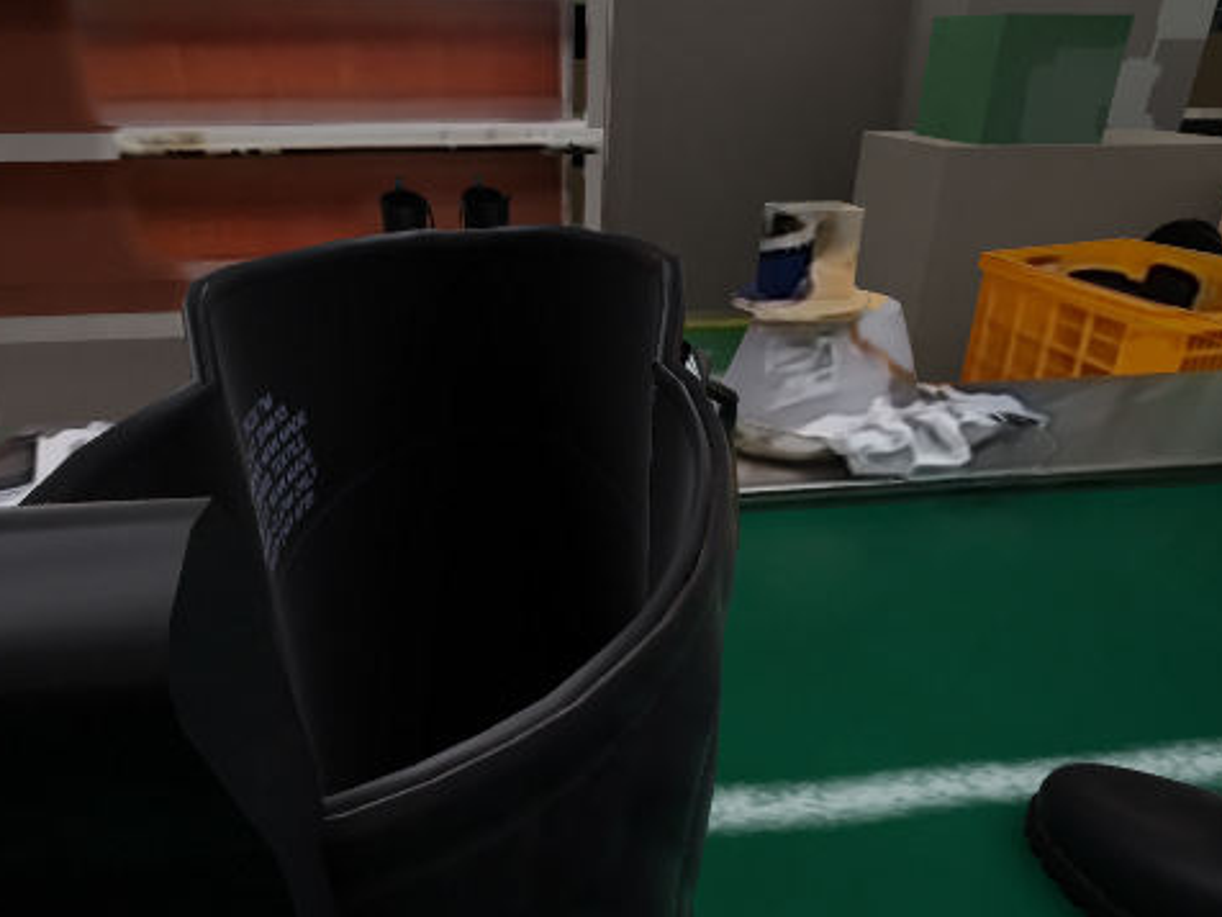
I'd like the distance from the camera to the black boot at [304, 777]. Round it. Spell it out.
three centimetres
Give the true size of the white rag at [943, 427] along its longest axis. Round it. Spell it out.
eighteen centimetres
